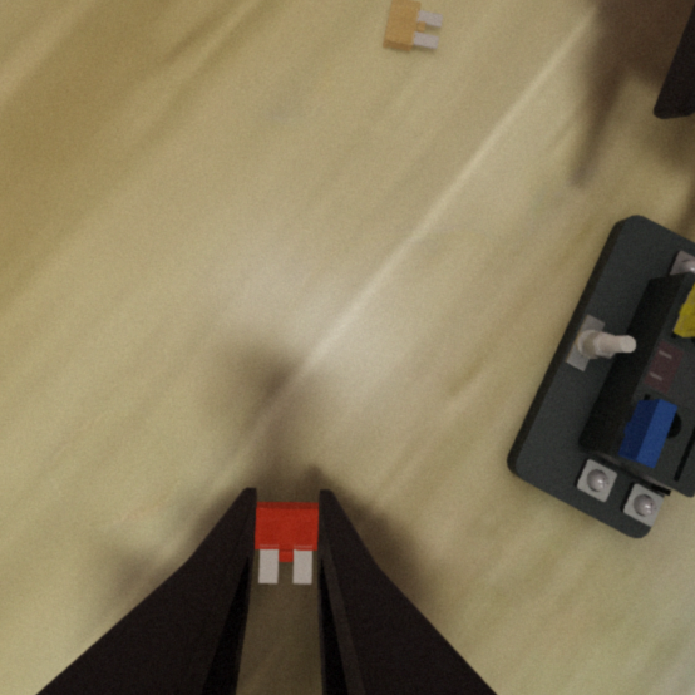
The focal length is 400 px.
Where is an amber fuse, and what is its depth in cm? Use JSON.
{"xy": [400, 28], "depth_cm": 14.2}
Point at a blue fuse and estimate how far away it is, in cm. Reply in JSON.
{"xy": [655, 418], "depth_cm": 10.5}
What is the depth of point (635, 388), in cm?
11.7
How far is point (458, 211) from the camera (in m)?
0.140
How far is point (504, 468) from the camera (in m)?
0.133
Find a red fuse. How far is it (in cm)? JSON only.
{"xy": [299, 527], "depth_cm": 10.1}
